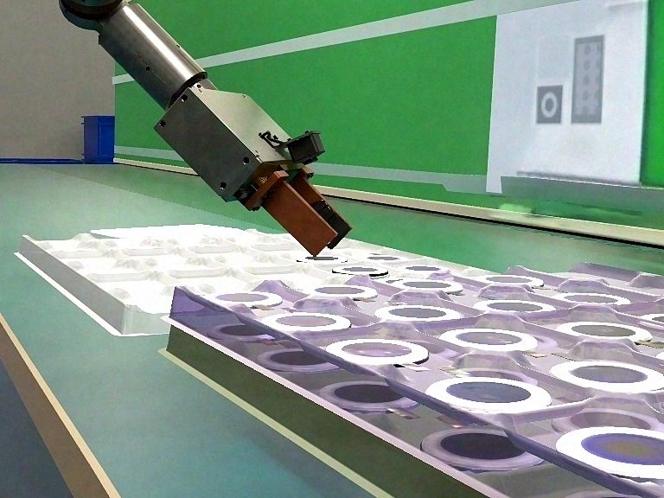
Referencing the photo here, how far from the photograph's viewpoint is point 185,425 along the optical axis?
0.403 metres

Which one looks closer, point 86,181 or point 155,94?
point 155,94

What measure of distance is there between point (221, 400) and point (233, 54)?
6.336ft

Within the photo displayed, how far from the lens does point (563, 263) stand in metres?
0.955

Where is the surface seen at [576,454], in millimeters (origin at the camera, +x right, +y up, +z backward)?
(68, -57, -272)

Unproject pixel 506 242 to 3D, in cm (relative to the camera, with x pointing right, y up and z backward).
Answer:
(20.1, 0.7, -113.5)

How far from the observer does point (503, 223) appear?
1.397 m

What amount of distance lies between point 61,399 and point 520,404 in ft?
0.715

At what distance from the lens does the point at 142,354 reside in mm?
529

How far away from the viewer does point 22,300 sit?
690 millimetres

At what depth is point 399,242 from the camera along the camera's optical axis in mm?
1114

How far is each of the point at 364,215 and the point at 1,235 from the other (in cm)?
56.2

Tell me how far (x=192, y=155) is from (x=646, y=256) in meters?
0.517

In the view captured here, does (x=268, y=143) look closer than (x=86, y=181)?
Yes

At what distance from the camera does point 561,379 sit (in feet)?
1.175

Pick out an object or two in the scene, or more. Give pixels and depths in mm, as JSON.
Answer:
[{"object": "bar", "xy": [465, 13], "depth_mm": 1386}, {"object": "rail", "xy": [423, 204], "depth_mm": 1515}]

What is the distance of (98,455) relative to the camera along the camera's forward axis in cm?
36.4
